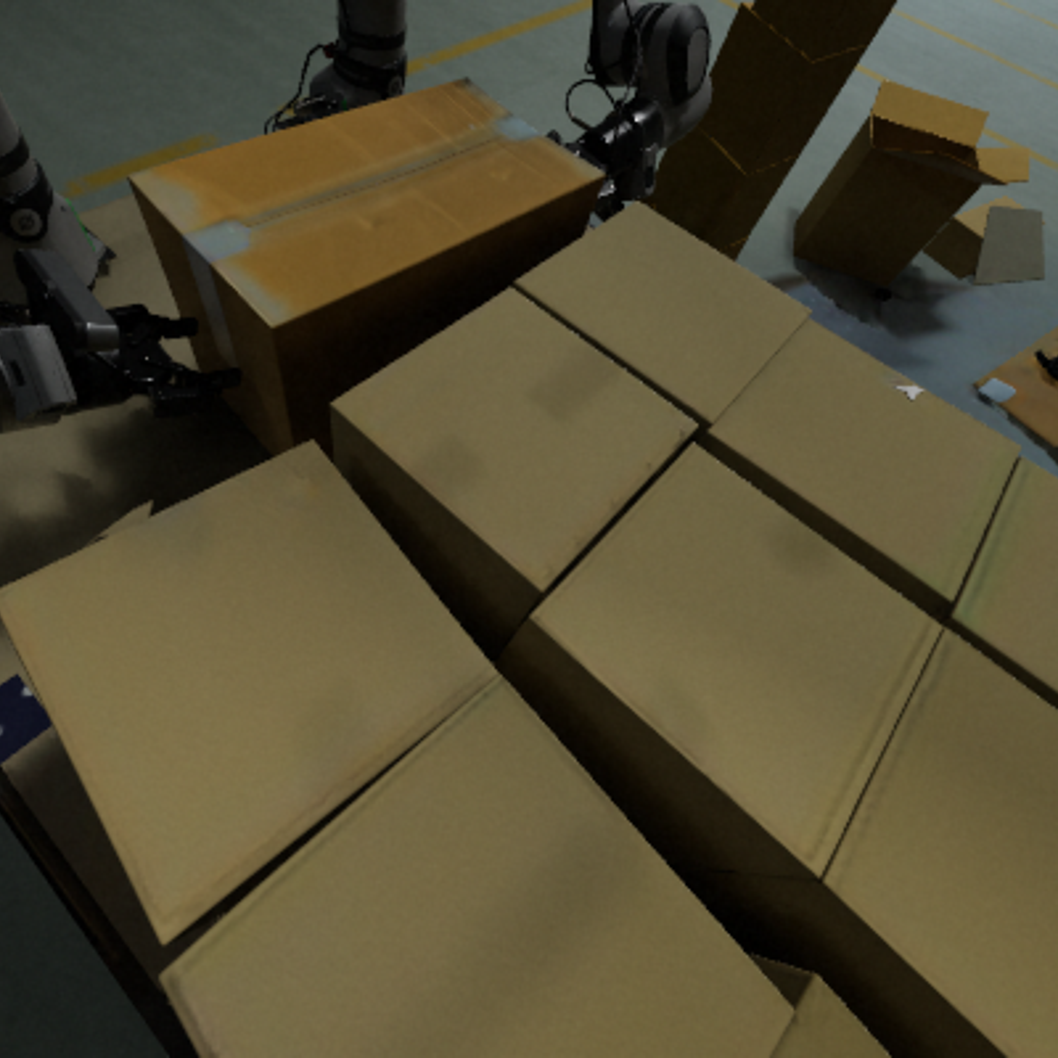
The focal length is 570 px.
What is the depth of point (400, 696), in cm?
40.2
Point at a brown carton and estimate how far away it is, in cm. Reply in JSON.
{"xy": [691, 308], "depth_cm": 64.3}
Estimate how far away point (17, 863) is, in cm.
125.9
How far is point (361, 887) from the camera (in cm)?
33.6
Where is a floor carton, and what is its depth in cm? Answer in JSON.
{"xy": [760, 96], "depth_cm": 173.3}
